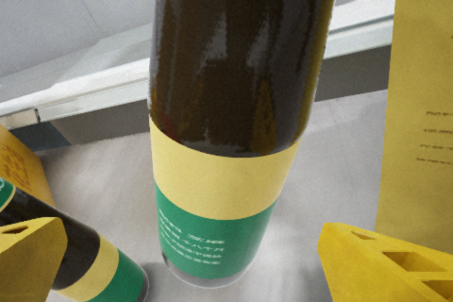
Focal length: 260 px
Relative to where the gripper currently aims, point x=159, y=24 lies 0.7cm to the left and 6.7cm up.
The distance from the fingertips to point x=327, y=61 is 40.2cm.
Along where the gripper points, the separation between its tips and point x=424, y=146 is 8.0cm.
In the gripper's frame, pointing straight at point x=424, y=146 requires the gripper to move down.
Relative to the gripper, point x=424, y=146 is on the right.
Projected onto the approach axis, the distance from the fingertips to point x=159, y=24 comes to 1.2cm.
